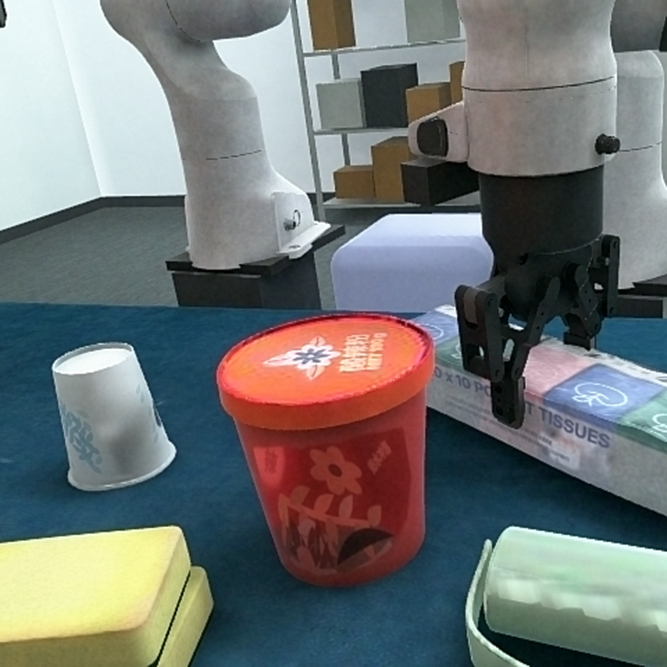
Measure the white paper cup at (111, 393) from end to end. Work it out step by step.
Actual size ≈ 10.4 cm
Edges: (104, 343), (125, 486)
Size in pixels = sqrt((125 - 104)^2 + (486 - 343)^2) = 145 px
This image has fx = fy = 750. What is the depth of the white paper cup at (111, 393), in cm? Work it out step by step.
Depth = focal length * actual size / size in pixels = 750 * 10.4 / 145 = 53.8 cm
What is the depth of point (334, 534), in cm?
39.4
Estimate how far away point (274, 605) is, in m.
0.403
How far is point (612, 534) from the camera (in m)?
0.433
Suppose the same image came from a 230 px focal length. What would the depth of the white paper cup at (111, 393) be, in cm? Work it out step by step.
Depth = focal length * actual size / size in pixels = 230 * 10.4 / 145 = 16.5 cm
